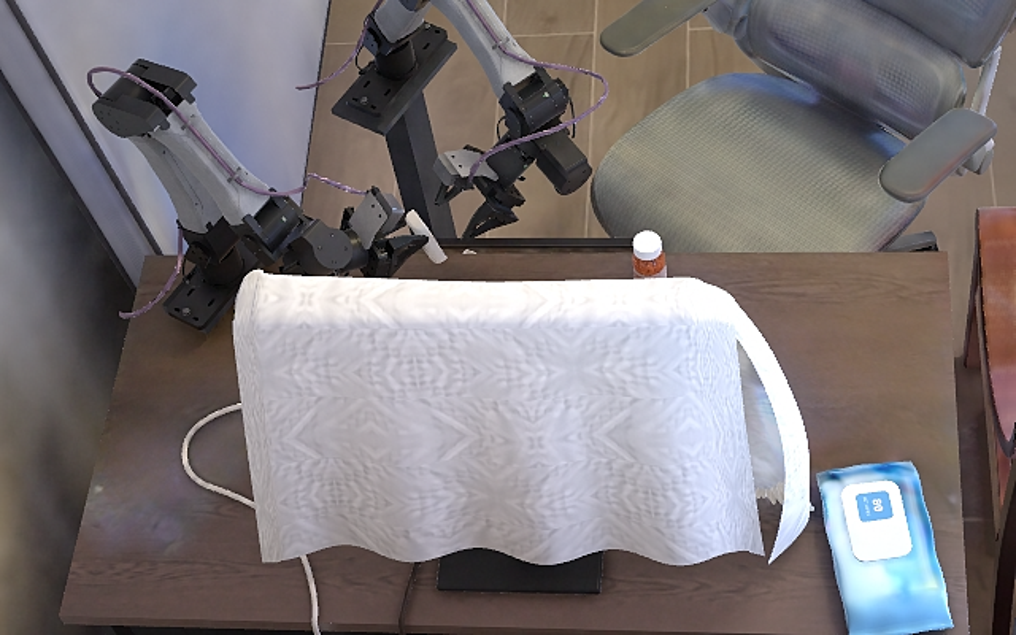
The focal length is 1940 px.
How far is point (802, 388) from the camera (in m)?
2.700
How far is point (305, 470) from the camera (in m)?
2.453
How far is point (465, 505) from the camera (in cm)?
247.2
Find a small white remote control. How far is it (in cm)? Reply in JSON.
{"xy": [418, 224], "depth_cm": 273.8}
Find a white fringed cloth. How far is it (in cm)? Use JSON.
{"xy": [518, 461], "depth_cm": 239.0}
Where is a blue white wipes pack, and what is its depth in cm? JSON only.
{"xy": [905, 564], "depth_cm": 247.6}
